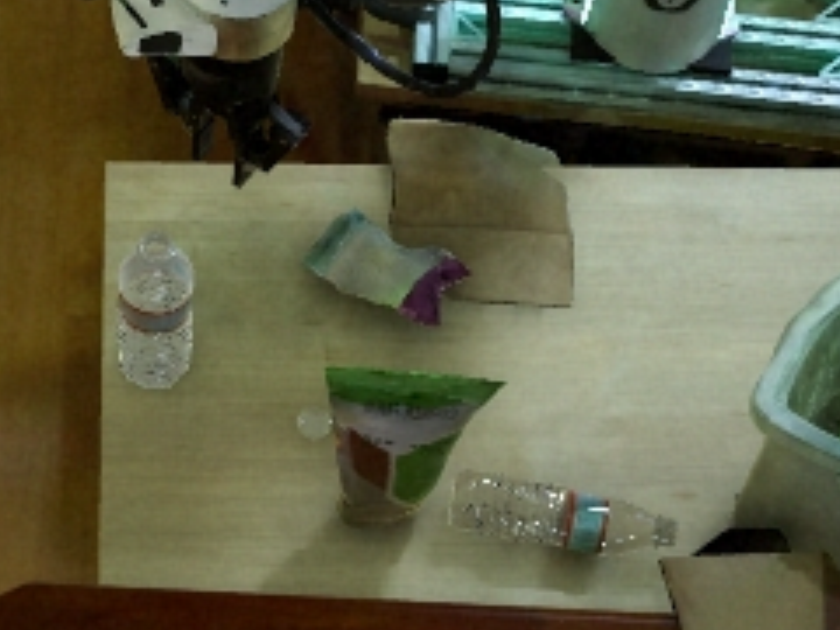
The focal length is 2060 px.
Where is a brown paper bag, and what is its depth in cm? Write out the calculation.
Position in the image: (442, 197)
Edge pixels: (392, 213), (569, 213)
Apparent span = 569 - 392 = 177 px
Real span ≈ 16.9 cm
Depth = focal length × real span / apparent span = 2060 × 16.9 / 177 = 196.7 cm
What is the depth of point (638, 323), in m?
1.912
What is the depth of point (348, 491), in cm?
174.4
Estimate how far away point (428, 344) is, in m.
1.895
